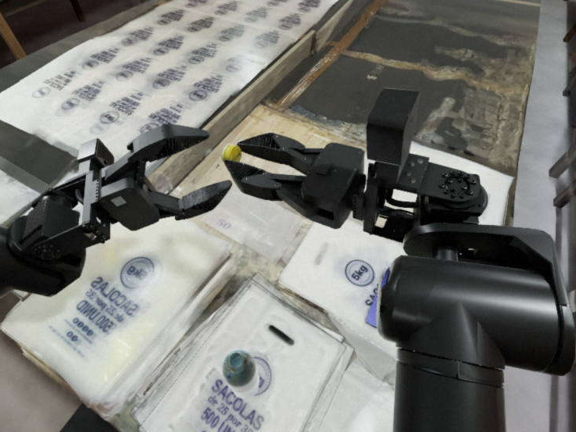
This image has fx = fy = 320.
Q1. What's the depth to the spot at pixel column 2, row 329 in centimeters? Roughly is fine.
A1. 59 centimetres.

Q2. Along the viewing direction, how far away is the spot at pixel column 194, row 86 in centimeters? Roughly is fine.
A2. 129 centimetres.

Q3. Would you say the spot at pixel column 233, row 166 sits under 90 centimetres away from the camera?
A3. Yep.

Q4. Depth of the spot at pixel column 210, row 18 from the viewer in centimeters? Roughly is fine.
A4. 170 centimetres.

